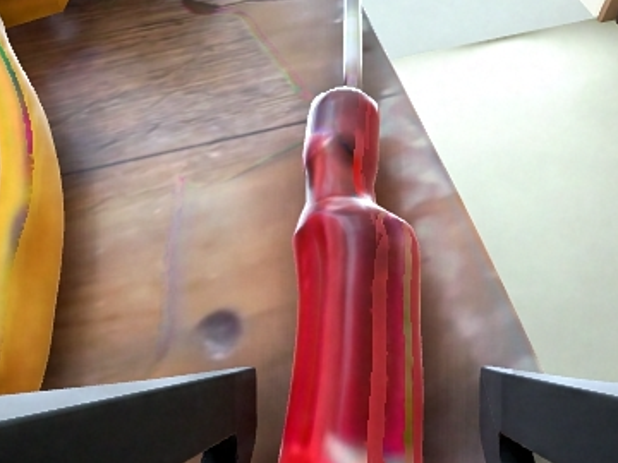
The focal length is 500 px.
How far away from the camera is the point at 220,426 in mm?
85

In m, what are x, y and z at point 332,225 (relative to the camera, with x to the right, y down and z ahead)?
(0.006, -0.003, 0.107)

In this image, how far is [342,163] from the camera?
0.12 m

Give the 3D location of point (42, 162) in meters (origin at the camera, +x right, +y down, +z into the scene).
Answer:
(-0.063, -0.019, 0.129)

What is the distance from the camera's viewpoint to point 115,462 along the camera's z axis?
55 mm

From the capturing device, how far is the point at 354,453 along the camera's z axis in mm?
86

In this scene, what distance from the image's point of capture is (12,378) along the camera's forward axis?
4.34 inches

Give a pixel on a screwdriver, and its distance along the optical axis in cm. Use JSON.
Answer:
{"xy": [345, 302], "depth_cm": 9.8}

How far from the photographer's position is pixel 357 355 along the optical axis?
0.09 meters

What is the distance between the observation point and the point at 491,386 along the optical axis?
0.09 metres

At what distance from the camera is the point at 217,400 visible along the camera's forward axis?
0.08 meters
